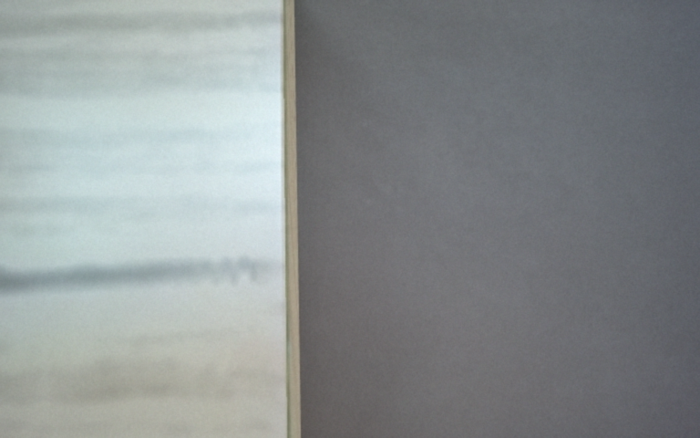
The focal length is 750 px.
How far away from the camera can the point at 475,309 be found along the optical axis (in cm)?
33.4

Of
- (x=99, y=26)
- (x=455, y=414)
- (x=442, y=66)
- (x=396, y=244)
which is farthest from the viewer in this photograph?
(x=442, y=66)

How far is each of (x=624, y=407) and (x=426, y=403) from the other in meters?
0.086

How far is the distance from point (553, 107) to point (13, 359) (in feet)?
1.011

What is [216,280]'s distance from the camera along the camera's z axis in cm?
11.9

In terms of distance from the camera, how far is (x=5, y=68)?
130mm

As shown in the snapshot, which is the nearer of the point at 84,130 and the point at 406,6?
the point at 84,130

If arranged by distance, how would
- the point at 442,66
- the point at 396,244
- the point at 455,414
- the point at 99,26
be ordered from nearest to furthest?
the point at 99,26, the point at 455,414, the point at 396,244, the point at 442,66

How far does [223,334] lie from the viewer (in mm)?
116

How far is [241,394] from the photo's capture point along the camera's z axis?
4.47 inches

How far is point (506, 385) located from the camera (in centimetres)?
32.3

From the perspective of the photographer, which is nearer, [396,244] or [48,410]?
[48,410]

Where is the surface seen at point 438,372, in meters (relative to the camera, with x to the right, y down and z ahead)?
(0.038, 0.067, 0.323)

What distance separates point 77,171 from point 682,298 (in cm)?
29.6

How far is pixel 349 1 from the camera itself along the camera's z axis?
15.14 inches

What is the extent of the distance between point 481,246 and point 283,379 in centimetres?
24.0

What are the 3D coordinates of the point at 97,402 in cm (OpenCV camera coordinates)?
(-3.8, 2.8, 11.2)

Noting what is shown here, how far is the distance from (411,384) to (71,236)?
22.4 centimetres

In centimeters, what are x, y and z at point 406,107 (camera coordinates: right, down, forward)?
(2.8, -5.5, 36.6)

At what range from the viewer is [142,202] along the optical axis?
123 millimetres

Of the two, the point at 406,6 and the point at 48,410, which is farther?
the point at 406,6

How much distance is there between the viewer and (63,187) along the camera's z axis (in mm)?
123

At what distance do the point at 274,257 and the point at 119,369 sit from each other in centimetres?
2.9
